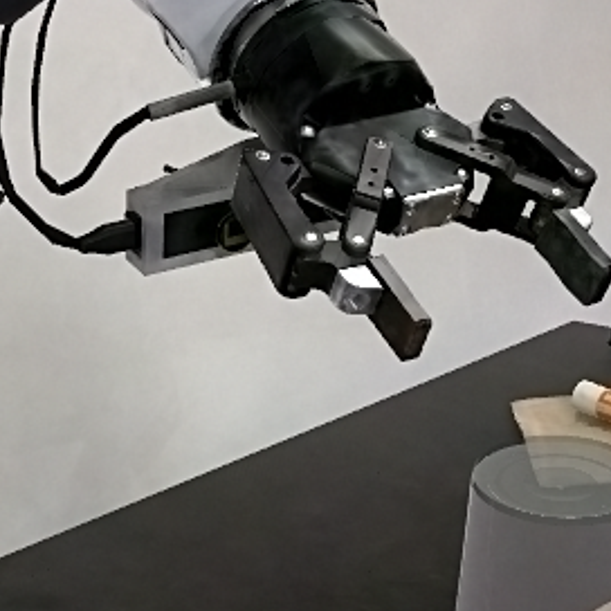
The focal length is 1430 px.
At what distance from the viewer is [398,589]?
69.0cm

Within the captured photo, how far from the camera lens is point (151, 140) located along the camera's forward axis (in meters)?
1.63

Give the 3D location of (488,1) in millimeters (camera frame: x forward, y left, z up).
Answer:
(2083, -264, 439)

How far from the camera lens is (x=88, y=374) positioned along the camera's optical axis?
1635 mm

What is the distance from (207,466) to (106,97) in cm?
52.1

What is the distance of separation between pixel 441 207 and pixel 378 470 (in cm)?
25.4

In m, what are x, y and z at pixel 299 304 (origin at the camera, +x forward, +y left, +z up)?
(1.906, 0.008, 0.001)

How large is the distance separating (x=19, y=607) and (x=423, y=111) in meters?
0.30

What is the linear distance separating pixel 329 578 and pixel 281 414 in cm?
123.1

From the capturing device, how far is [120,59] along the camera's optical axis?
5.131 feet

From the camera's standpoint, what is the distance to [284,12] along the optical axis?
60.9cm

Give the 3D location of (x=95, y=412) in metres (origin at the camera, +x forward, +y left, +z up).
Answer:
(1.657, 0.244, -0.124)

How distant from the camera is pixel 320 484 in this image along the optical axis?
31.17 inches

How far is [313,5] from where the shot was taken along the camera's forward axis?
0.61 metres

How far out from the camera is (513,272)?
7.589ft

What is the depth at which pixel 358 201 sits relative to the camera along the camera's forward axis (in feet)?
1.83

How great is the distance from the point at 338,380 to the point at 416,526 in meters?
1.27
